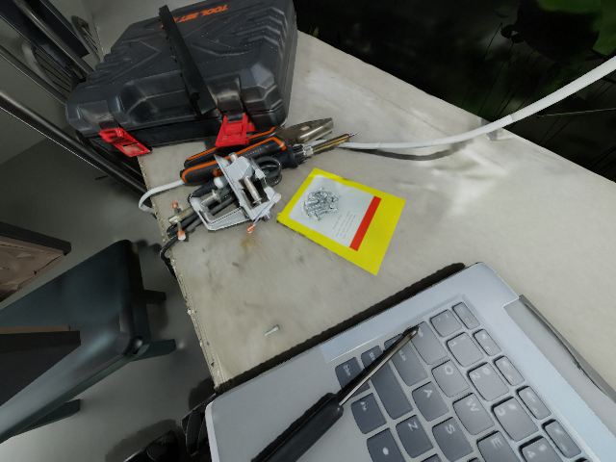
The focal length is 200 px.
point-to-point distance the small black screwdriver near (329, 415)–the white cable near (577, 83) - 26.5 cm
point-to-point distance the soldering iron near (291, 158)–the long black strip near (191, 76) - 14.2 cm
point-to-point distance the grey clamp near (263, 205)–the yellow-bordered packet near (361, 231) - 10.1 cm
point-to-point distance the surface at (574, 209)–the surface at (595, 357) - 11.4 cm
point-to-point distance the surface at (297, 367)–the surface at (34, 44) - 122.6 cm
